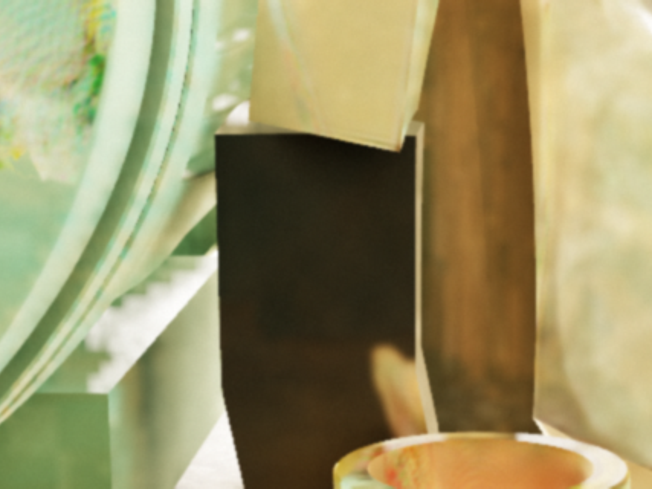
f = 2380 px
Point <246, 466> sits forty-five centimetres from the camera.
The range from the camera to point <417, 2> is forty-three centimetres.
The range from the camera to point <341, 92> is forty-three centimetres.
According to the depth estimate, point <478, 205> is fifty-two centimetres from the camera.
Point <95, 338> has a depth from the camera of forty-nine centimetres.
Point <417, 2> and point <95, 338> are eleven centimetres apart.
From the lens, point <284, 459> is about forty-five centimetres away.
